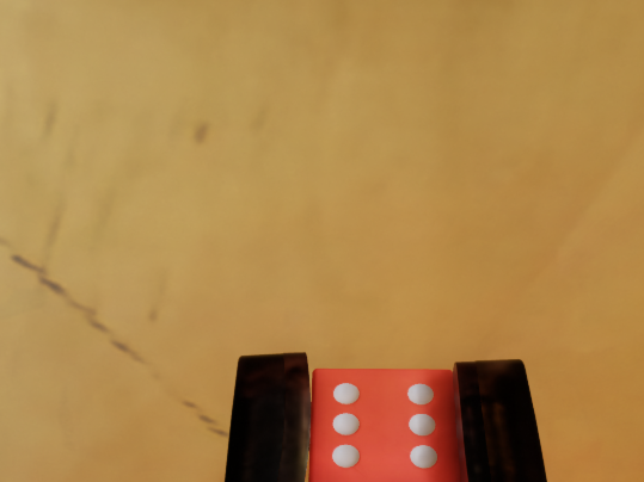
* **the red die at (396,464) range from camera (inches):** 4.5
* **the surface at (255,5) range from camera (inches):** 5.5
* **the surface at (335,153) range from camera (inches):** 6.2
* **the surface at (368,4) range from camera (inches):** 5.5
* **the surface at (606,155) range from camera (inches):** 6.2
